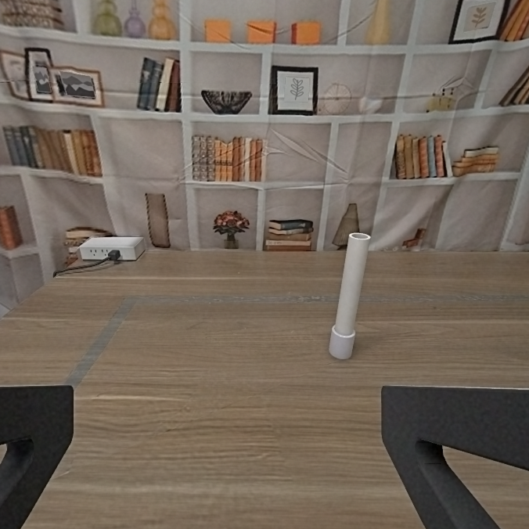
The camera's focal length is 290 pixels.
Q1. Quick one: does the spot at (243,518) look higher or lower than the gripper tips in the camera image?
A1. The spot at (243,518) is lower in the camera image.

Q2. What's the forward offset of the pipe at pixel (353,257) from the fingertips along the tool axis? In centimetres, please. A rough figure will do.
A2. The pipe at pixel (353,257): 30 cm.

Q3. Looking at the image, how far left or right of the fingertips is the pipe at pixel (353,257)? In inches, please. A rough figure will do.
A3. Approximately 6 in right.

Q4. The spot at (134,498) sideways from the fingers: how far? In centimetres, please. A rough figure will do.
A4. It comes to 10 cm left.

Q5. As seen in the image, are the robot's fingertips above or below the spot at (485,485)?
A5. In the image, the robot's fingertips are above the spot at (485,485).

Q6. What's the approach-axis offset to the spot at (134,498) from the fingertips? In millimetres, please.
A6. Still 202 mm.

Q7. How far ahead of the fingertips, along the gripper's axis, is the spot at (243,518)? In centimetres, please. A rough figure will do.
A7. 19 cm more.

